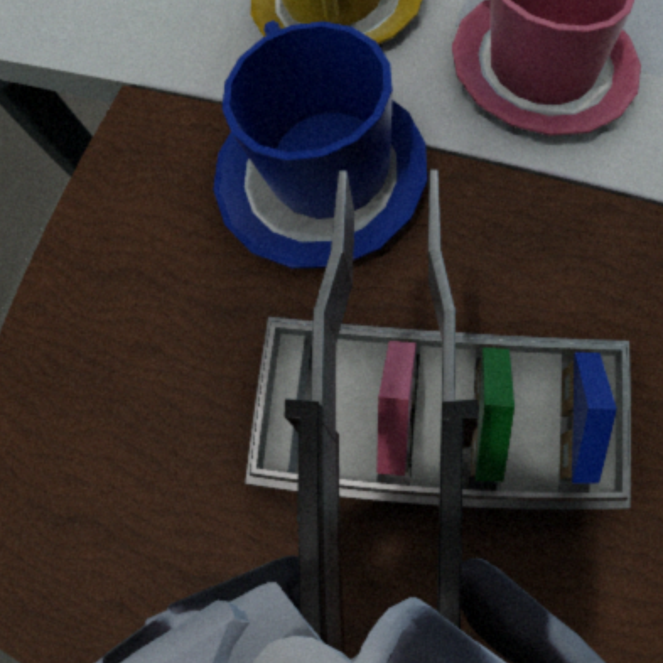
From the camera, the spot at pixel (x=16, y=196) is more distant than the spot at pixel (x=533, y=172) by 95 cm.
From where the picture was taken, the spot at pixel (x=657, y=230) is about 23 cm away.
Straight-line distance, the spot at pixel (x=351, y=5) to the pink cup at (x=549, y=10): 10 cm.
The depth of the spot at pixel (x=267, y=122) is 25 cm.
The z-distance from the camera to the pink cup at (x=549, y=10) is 25 cm.
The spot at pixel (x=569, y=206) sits 24 cm from the camera.
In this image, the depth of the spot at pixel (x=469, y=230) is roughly 25 cm.
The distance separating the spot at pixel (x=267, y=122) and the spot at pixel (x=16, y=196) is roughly 117 cm.
